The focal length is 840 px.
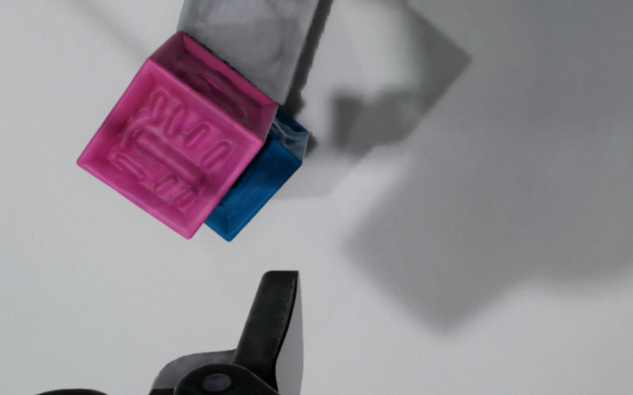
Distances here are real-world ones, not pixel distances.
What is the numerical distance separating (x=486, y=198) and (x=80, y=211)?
0.712ft

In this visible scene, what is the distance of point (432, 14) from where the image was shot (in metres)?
0.411

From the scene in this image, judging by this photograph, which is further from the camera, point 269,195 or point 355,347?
point 355,347

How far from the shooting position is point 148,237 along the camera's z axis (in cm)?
46.2

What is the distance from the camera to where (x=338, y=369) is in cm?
48.4

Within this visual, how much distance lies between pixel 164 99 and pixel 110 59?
11.8 centimetres

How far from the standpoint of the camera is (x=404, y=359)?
48.0 centimetres

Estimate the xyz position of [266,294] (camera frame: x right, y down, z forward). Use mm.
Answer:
(-9, 17, 146)

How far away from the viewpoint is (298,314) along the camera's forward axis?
14.6 centimetres

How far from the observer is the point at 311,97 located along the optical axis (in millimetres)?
429

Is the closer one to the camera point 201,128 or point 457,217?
point 201,128

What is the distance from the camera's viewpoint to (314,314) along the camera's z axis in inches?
18.61

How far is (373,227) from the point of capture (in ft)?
1.483

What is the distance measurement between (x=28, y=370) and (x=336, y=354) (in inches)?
7.05

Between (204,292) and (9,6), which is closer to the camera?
(9,6)

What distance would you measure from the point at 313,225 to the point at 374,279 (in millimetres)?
46

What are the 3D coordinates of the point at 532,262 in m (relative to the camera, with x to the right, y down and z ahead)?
(0.118, 0.035, 0.454)
